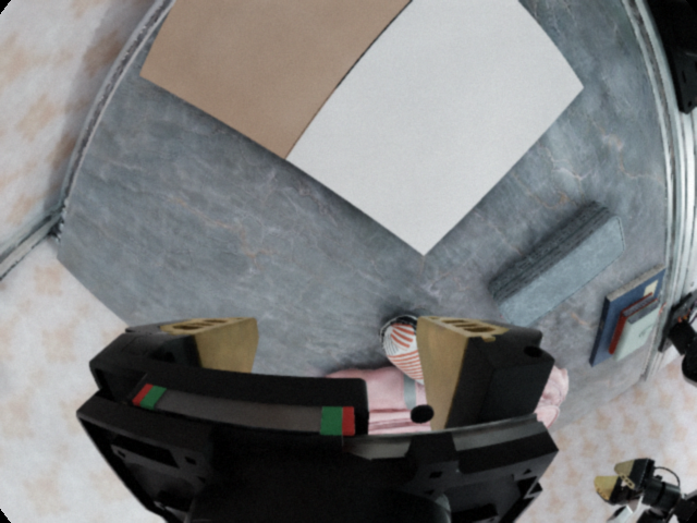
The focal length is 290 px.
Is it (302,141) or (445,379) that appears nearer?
(445,379)

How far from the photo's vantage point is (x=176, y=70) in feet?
0.502

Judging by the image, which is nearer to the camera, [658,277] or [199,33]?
[199,33]

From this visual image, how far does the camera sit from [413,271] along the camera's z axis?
0.904ft

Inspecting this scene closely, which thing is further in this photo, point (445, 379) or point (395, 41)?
point (395, 41)

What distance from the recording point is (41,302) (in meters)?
0.237

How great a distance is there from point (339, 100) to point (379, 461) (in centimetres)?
19.6

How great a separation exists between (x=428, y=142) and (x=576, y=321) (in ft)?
1.122

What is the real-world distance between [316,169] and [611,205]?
12.05 inches

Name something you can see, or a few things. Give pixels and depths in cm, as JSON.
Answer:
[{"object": "dark blue book", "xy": [606, 323], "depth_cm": 30.8}, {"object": "blue grey pencil case", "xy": [561, 278], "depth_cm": 23.3}, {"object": "green wallet", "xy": [638, 332], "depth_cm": 28.2}]

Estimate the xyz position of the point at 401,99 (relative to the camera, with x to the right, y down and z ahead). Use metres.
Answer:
(0.035, -0.109, 0.175)

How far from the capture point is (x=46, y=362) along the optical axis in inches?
8.32

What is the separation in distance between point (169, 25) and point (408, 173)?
21.1 centimetres

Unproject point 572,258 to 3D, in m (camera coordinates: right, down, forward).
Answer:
(0.210, -0.003, 0.221)

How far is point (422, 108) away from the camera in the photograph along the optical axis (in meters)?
0.178

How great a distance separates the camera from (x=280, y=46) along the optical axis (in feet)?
0.499

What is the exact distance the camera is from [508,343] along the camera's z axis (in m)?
0.071

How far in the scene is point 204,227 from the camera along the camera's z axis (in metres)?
0.250
